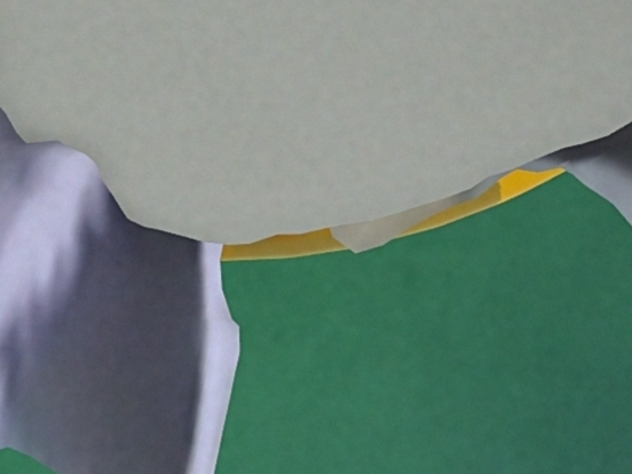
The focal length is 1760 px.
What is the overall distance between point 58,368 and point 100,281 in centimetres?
2.3

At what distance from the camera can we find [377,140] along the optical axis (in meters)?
0.411

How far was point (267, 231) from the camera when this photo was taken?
0.416 m

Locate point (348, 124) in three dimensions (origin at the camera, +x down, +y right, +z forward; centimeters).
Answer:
(-2.6, 0.8, 41.1)

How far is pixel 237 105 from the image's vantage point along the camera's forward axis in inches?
16.25

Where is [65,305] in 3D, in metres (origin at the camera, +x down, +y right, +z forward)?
(0.016, -0.058, 0.412)

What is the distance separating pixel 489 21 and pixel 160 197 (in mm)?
88

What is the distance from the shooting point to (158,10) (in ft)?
1.356

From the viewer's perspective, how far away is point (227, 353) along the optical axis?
0.418m

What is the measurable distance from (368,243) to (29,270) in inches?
3.38

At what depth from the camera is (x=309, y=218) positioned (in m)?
0.414

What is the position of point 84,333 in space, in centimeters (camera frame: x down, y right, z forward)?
(2.2, -5.4, 41.3)

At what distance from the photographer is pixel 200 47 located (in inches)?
16.26

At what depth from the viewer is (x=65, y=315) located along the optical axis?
1.353ft

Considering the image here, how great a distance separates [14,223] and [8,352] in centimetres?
3.0

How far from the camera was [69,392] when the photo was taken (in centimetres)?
41.4
